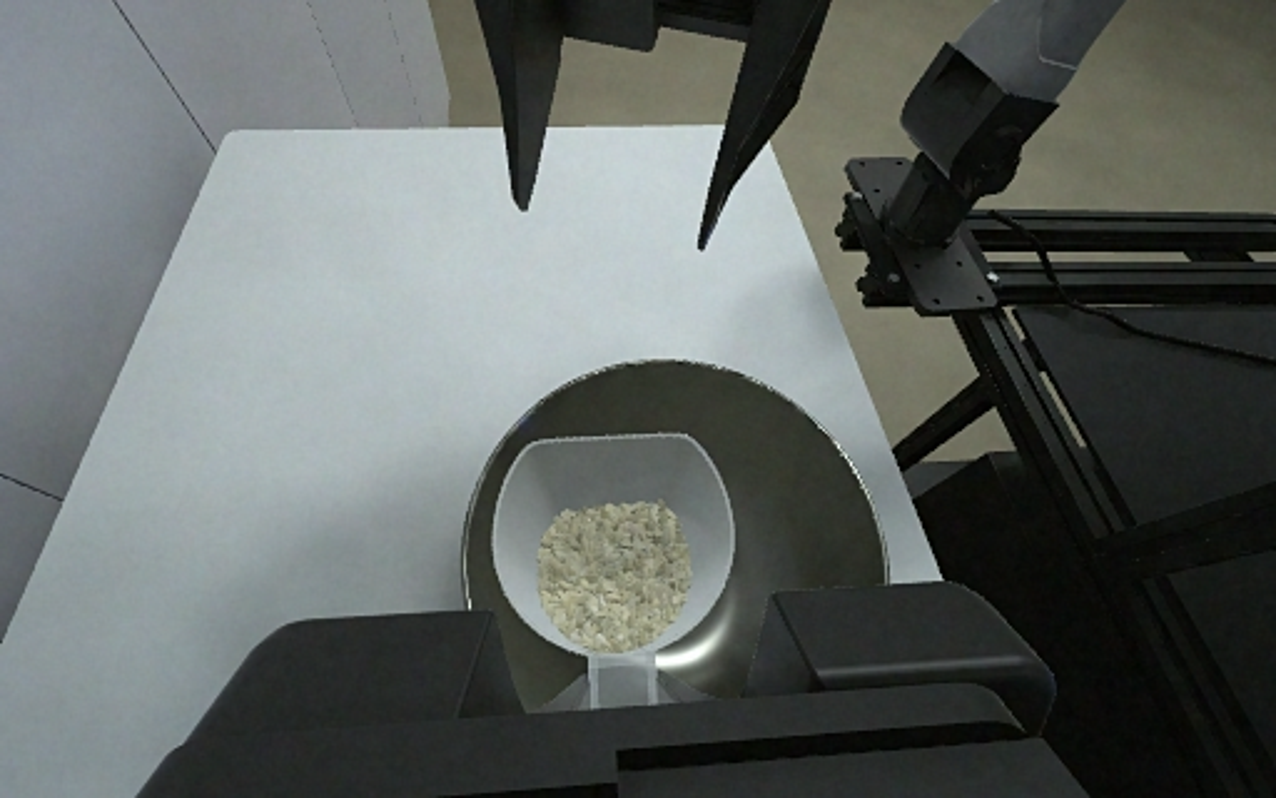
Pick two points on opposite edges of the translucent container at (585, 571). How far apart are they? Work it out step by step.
True size ~ 6.6 cm
Edge pixels: (496, 571), (730, 571)
Apparent size = 730 - 496 = 234 px
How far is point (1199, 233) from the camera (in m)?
0.561
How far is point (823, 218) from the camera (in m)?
1.676
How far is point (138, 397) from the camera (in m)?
0.393
